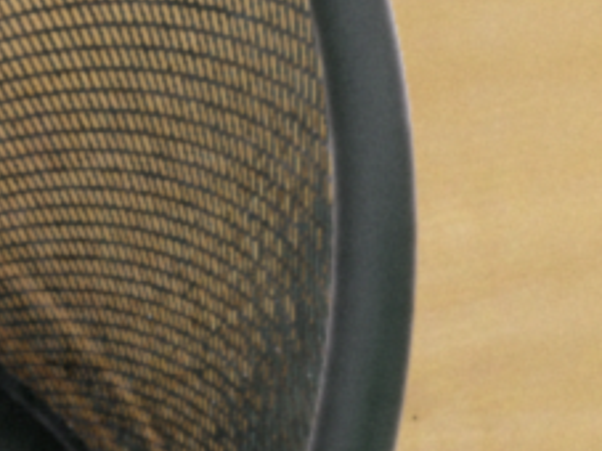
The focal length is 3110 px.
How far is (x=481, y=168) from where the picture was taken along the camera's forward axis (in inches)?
23.14

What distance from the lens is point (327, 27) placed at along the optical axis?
307mm

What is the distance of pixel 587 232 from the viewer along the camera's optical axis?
0.58m

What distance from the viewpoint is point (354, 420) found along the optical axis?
290mm

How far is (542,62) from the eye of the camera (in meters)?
0.60

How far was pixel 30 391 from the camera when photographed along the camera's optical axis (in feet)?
1.84

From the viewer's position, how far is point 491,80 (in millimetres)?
595

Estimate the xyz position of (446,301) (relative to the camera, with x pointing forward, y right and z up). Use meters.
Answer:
(0.578, 0.027, -0.014)

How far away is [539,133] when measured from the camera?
1.938 feet

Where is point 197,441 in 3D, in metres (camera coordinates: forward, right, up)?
(0.476, -0.016, -0.033)

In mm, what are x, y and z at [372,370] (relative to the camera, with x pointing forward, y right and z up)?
(292, 7, -14)

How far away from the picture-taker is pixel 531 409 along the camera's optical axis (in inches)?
22.43
